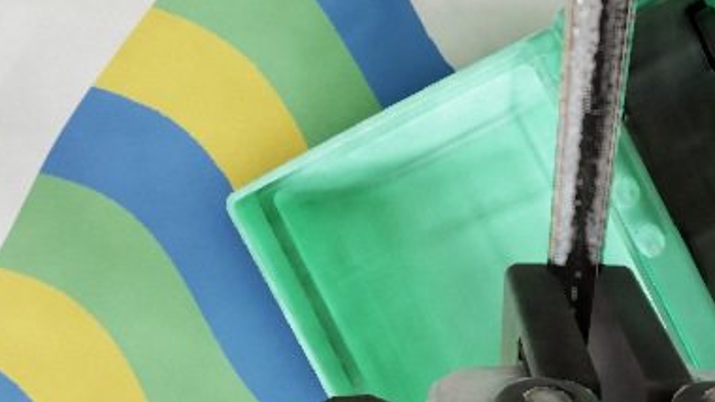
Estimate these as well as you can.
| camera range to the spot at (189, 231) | 28.8 cm |
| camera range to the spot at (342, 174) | 27.3 cm |
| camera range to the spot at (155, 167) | 28.6 cm |
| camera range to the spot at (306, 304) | 26.9 cm |
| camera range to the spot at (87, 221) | 28.3 cm |
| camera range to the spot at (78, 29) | 28.0 cm |
